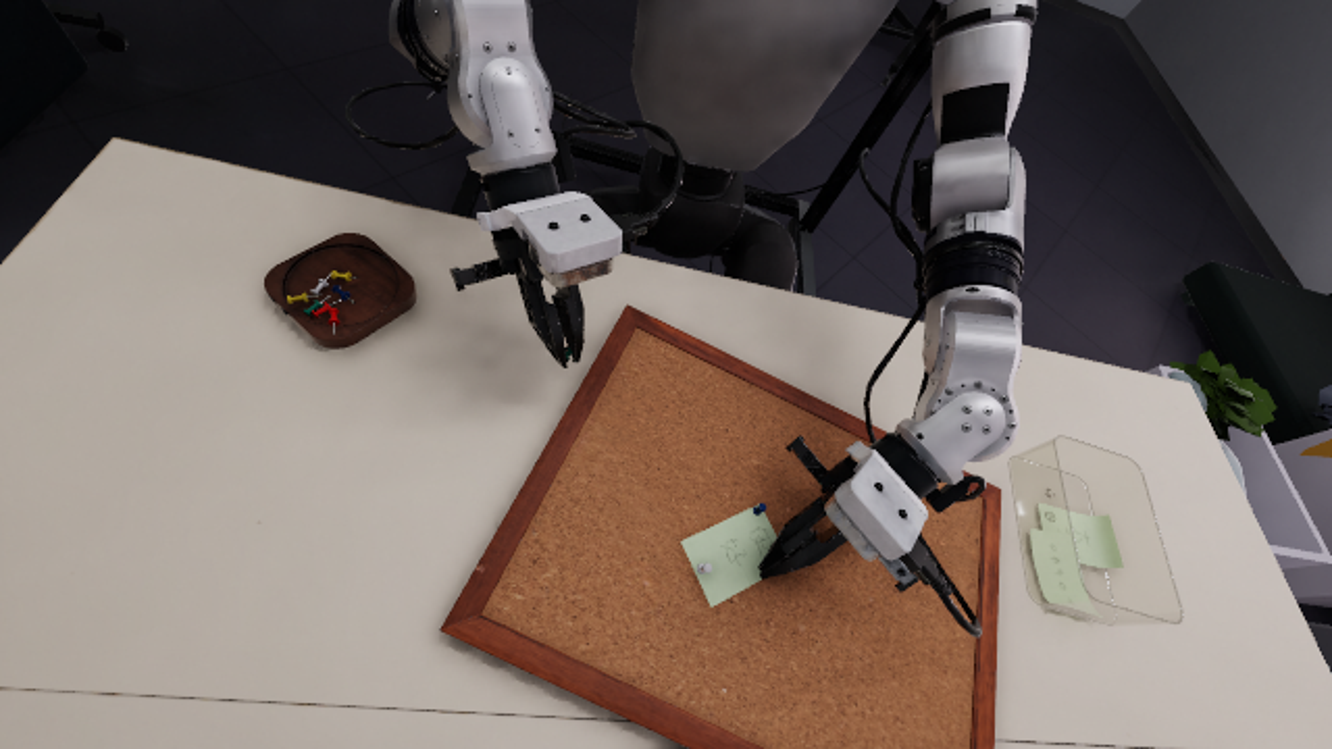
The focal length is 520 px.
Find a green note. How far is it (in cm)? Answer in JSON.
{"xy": [744, 539], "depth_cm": 41.1}
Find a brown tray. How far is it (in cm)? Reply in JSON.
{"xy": [300, 273], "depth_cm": 42.6}
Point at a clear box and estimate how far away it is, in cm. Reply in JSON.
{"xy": [1102, 473], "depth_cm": 52.9}
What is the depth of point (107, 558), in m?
0.320
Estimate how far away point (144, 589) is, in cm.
31.7
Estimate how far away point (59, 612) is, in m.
0.303
